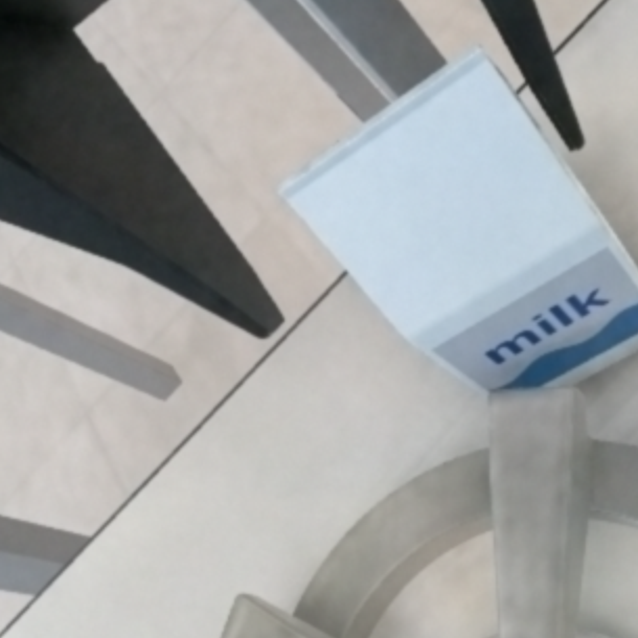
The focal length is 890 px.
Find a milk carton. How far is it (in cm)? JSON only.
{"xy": [457, 212], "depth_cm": 14.6}
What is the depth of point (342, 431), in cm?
22.1
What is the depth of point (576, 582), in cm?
15.6
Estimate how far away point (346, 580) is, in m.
0.193
